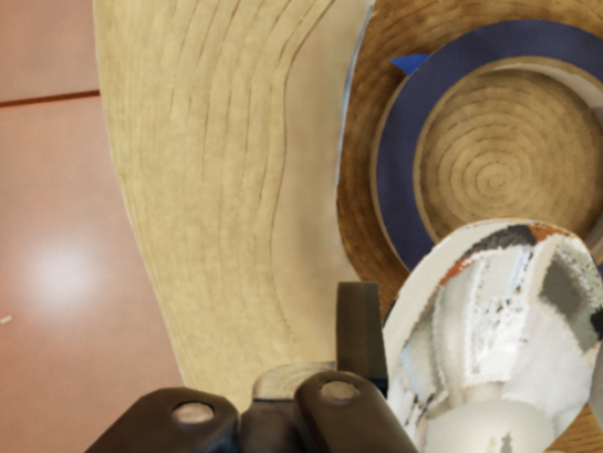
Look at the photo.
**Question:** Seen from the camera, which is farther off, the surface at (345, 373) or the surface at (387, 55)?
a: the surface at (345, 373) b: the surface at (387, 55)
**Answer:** b

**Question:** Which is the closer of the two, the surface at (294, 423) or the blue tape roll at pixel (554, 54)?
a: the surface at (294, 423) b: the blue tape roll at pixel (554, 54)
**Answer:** a

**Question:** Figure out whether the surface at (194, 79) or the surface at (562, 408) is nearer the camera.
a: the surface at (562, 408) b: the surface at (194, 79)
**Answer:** a

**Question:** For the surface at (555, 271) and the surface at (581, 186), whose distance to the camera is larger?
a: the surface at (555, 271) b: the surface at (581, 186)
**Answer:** b

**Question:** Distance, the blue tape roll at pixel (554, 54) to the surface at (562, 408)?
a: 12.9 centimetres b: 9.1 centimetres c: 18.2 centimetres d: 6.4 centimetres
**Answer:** c

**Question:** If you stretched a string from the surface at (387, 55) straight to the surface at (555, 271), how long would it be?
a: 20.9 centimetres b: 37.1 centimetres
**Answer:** a

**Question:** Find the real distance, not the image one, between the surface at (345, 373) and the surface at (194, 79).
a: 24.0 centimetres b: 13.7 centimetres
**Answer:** b

